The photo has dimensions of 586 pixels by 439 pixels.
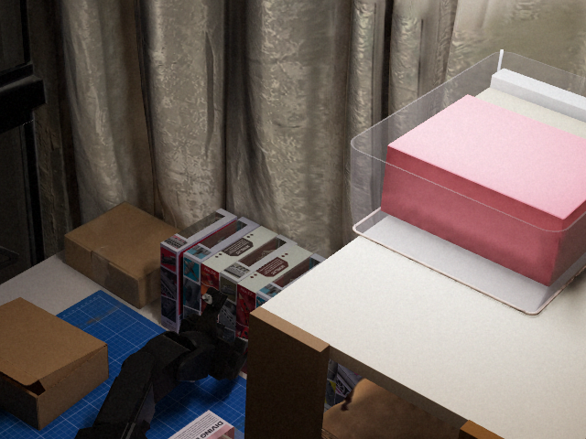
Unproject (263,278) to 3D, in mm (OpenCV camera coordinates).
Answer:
(-49, 97, 1824)

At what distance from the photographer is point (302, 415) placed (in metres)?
1.06

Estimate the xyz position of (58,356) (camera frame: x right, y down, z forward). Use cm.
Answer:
(-37.2, 21.7, 177.1)

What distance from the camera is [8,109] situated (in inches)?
82.94

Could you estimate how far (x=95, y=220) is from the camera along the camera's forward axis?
212.8 centimetres

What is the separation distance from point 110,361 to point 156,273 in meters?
0.20

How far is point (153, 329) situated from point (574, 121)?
38.26 inches

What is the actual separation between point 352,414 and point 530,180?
15.01 inches

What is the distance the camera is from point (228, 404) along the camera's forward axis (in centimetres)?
182.6

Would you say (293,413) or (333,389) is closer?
(293,413)

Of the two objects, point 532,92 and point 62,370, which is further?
point 62,370

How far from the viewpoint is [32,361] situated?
5.730 feet

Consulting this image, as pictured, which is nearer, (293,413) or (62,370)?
(293,413)

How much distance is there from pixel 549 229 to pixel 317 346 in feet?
0.84

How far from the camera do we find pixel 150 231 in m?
2.10

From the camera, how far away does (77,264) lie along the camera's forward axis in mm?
2099

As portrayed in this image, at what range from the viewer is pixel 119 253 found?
2.04 metres

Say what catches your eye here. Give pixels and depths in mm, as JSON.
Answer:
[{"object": "taped brown cardboard box", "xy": [118, 245], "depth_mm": 2065}, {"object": "teal figure box", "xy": [231, 236], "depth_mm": 1920}]
